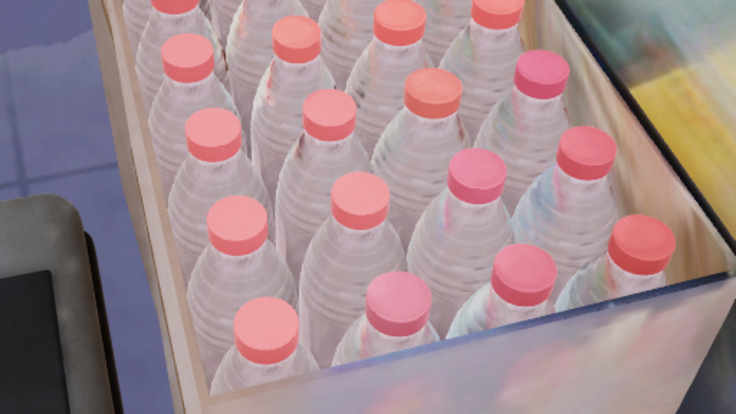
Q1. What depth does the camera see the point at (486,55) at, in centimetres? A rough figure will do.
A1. 66 cm.

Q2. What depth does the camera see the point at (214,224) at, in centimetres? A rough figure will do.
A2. 52 cm.

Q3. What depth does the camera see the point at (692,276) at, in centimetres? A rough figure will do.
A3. 55 cm.

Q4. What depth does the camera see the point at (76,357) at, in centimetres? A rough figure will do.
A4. 106 cm.

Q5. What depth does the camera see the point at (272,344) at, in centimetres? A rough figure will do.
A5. 47 cm.

